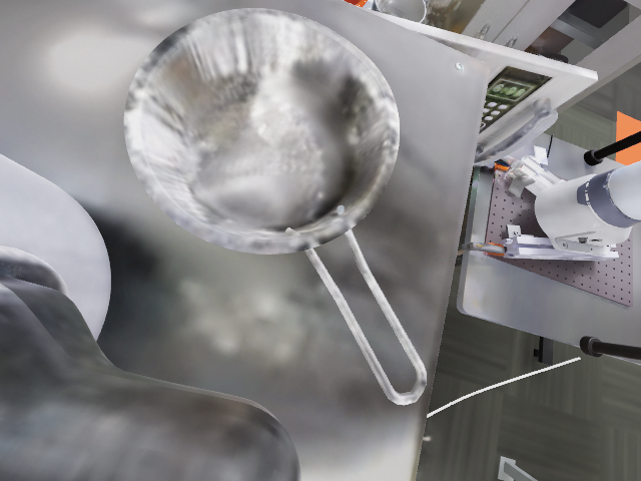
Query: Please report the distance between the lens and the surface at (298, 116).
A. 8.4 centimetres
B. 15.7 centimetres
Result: B
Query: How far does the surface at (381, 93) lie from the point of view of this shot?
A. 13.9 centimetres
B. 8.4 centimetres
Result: A
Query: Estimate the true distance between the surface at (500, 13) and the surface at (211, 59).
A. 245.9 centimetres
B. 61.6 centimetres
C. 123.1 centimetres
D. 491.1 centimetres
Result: C
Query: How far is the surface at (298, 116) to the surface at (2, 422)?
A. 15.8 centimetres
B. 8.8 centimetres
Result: A
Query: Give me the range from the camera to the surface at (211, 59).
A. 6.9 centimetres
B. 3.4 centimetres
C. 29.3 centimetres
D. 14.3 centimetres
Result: D
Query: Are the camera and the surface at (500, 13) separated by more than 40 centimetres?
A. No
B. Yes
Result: B
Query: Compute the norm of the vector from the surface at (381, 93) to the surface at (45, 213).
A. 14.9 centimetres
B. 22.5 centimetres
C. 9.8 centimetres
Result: A
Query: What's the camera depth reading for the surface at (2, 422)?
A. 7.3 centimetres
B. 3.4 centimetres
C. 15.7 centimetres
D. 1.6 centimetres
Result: B
